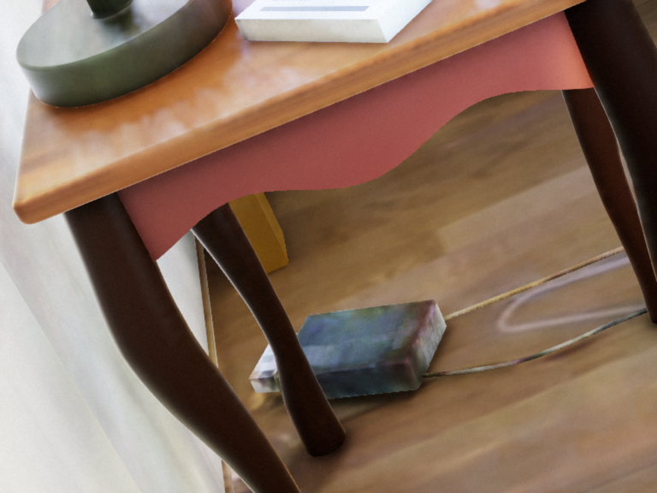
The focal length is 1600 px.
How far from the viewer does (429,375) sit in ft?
5.03

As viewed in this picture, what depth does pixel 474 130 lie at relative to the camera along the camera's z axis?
1899 millimetres

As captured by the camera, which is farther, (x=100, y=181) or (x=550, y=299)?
(x=550, y=299)

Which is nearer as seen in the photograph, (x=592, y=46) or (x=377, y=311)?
(x=592, y=46)

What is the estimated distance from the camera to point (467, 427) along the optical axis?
1.46m

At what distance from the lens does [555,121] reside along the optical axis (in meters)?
1.84

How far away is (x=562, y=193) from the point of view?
67.38 inches

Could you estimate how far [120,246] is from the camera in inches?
40.11

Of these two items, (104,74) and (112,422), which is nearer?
(104,74)

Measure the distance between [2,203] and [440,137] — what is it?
0.85m

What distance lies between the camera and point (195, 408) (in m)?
1.08

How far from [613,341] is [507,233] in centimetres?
25.1

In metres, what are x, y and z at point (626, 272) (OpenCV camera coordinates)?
(0.289, 0.025, 1.553)

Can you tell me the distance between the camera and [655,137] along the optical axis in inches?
39.46

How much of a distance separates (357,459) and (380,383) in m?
0.09

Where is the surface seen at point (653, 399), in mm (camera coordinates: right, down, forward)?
(282, 132, 1388)

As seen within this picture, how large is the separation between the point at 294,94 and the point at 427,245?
2.589 feet
